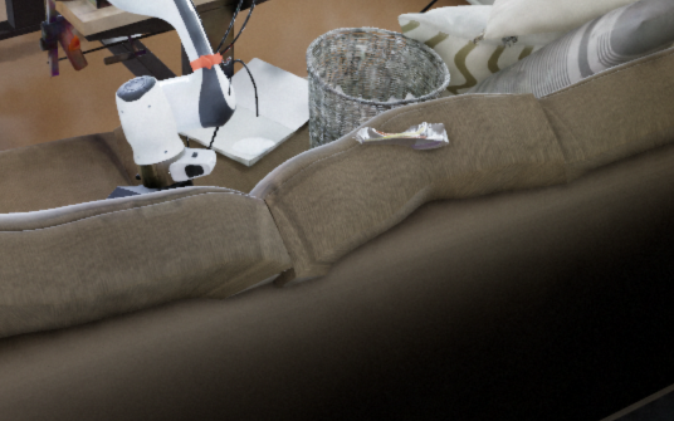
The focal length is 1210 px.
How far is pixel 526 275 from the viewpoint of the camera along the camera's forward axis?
205.0 cm

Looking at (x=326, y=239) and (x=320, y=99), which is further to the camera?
(x=320, y=99)

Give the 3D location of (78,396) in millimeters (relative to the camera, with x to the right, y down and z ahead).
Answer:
(-350, 253, 1702)

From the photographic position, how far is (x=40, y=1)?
3.571m

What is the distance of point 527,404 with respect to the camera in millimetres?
2284

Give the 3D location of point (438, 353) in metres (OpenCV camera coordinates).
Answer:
(0.171, 0.242, 2.053)

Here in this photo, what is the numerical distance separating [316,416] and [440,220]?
381mm

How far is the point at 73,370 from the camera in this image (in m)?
1.671

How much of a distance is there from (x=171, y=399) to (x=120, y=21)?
0.944m

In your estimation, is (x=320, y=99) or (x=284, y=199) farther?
(x=320, y=99)

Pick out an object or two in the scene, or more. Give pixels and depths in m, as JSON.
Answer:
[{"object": "couch", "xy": [133, 244], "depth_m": 1.665}, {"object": "grey wicker basket", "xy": [321, 137], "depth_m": 2.345}]

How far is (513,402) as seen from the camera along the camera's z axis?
7.407ft

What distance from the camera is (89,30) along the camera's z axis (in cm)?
242.3

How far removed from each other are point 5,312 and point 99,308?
124mm

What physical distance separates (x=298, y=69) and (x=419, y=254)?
1.882 metres

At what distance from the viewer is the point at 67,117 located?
3427mm

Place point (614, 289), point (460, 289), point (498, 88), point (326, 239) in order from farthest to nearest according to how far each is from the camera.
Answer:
point (498, 88)
point (614, 289)
point (460, 289)
point (326, 239)

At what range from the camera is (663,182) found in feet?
6.867
